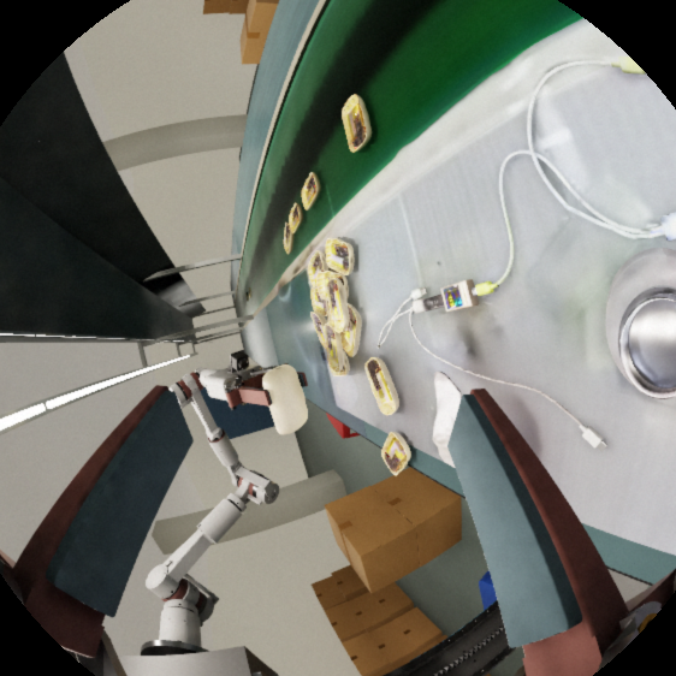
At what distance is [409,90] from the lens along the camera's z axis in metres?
0.25

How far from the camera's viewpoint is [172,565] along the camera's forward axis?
426 mm

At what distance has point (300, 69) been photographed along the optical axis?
48.1 cm

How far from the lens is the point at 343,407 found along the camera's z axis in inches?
27.32

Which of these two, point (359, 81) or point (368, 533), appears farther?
point (368, 533)

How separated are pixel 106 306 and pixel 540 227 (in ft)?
5.74

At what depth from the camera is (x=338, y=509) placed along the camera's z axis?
1598mm

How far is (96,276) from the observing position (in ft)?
3.54

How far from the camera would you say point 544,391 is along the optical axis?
0.652ft

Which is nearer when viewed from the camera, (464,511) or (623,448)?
(623,448)

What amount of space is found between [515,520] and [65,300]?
4.404ft

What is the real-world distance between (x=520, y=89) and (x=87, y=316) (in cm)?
152.6

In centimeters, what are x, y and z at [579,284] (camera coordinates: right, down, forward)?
(17.8, -4.2, 15.3)

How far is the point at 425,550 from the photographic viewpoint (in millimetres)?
1329

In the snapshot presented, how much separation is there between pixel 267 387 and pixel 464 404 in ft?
1.06

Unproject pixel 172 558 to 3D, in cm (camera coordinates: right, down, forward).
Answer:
(-40.8, 52.8, 45.1)

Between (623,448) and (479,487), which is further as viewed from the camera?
(623,448)

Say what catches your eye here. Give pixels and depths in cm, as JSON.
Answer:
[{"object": "cream rounded tray", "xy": [339, 309], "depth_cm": 49.4}, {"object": "white usb cable", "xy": [486, 289], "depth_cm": 23.1}]
